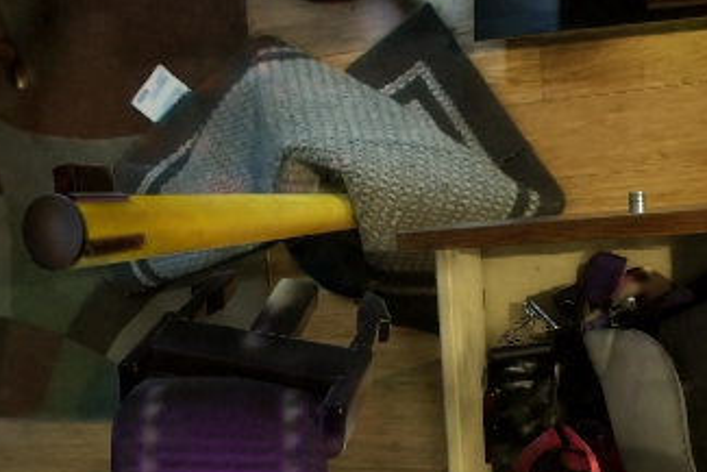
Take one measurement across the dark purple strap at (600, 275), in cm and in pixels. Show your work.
True size ≈ 4.9 cm
Edge pixels: (587, 299), (614, 254)
Size in pixels = √((614 - 587)² + (299 - 254)²) = 52 px
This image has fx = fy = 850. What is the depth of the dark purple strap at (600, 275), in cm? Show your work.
Distance = focal length · true size / size in pixels = 850 · 4.9 / 52 = 80.1 cm
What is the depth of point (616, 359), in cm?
71.3
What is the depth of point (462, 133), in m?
1.551
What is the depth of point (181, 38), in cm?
173.0
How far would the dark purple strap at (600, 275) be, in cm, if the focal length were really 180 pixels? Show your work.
Distance = focal length · true size / size in pixels = 180 · 4.9 / 52 = 17.0 cm
